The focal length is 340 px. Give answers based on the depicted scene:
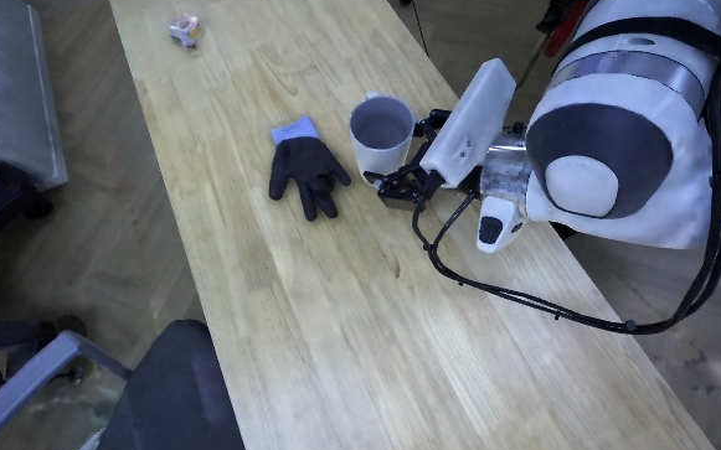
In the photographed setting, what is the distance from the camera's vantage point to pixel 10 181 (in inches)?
44.21

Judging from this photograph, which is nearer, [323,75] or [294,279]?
[294,279]

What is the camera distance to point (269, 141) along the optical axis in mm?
583

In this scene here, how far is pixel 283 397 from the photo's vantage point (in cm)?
45.6

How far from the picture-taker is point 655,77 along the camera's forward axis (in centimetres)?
21.0

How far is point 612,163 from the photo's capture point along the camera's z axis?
0.721 feet

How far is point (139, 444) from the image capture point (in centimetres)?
64.2

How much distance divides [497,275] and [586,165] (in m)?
0.288

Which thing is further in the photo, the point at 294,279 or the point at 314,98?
the point at 314,98

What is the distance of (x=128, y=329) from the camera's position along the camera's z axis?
45.89 inches

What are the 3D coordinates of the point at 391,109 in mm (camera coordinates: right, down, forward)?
(41, -158, 467)

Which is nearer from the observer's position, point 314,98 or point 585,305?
point 585,305

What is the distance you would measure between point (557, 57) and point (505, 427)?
1512 millimetres

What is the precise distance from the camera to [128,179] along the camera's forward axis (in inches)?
53.37

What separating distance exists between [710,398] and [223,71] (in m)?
1.535

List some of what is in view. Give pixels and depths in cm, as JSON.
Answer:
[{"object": "small tape roll", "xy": [186, 35], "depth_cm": 64.4}, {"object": "black glove", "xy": [317, 180], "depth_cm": 52.6}]

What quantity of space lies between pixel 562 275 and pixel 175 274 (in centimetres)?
120.2

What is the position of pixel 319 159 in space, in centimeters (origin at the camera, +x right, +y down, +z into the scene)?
(-6.7, -10.7, 55.2)
